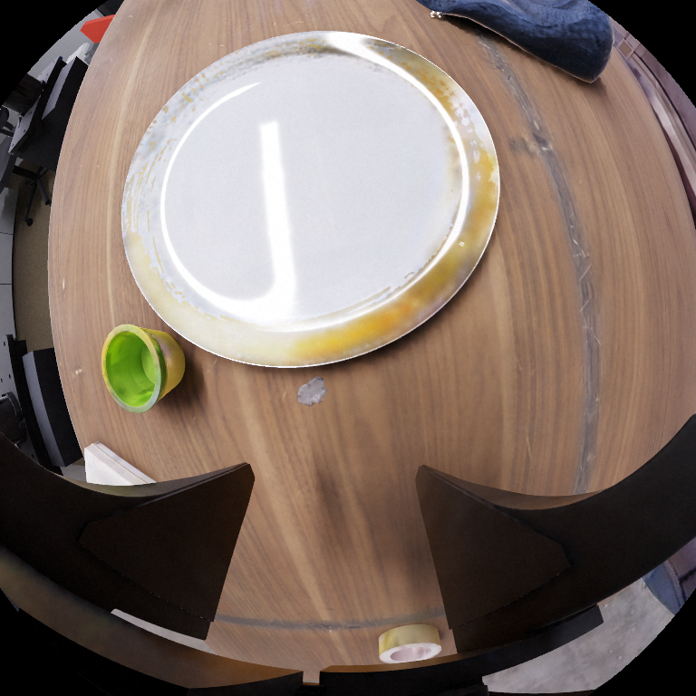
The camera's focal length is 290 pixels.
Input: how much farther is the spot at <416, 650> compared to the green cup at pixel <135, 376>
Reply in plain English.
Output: Relative to the camera, the spot at <416, 650> is deeper than the green cup at pixel <135, 376> by 34mm.
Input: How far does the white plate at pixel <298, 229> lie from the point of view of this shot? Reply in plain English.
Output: From where the picture was taken, the white plate at pixel <298, 229> is about 167mm away.
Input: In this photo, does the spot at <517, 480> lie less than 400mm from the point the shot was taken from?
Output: yes
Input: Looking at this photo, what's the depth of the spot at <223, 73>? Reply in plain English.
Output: The camera is separated from the spot at <223, 73> by 144mm.
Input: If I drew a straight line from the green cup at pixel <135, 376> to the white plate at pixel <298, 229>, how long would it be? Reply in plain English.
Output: The distance from the green cup at pixel <135, 376> to the white plate at pixel <298, 229> is 153mm.
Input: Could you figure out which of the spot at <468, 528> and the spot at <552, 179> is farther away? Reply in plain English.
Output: Of the spot at <468, 528> and the spot at <552, 179>, the one sitting further away is the spot at <552, 179>.
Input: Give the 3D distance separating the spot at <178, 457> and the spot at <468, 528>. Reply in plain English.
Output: The vector from the spot at <178, 457> to the spot at <468, 528> has a length of 213mm.
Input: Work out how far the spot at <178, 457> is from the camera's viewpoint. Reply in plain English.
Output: From the viewpoint of this photo, the spot at <178, 457> is 191mm away.
